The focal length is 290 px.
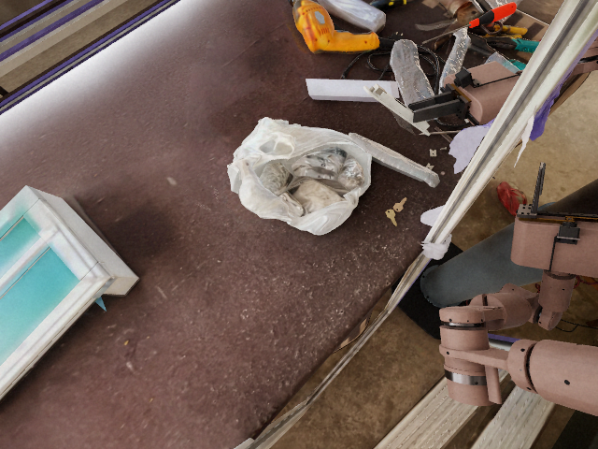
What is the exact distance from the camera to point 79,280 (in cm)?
57.6

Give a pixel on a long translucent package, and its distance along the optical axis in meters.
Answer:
(387, 160), 0.715 meters

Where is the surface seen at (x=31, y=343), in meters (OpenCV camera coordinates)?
(-0.513, 0.228, 0.558)

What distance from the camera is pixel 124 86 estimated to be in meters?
0.886

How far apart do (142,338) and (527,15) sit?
4.571 feet

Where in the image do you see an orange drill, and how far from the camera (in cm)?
(332,36), 84.5 cm

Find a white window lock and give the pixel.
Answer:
(395, 108)

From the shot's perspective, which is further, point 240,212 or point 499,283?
point 499,283

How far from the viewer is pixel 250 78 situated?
870 millimetres

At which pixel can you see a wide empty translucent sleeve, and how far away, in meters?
(410, 87), 0.796 meters

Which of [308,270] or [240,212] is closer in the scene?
[308,270]

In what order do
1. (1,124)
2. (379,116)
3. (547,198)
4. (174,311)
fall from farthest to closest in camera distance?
(547,198), (1,124), (379,116), (174,311)

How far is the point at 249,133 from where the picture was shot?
31.35 inches

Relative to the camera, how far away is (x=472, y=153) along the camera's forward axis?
15.76 inches

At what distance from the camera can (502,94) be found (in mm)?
527

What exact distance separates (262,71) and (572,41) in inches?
30.80

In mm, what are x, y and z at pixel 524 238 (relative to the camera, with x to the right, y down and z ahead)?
(414, 27, 534)

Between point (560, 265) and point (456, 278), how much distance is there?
622mm

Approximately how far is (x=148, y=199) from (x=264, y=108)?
15.76 inches

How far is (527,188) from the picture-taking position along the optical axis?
1631mm

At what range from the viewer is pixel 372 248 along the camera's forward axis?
66.0cm
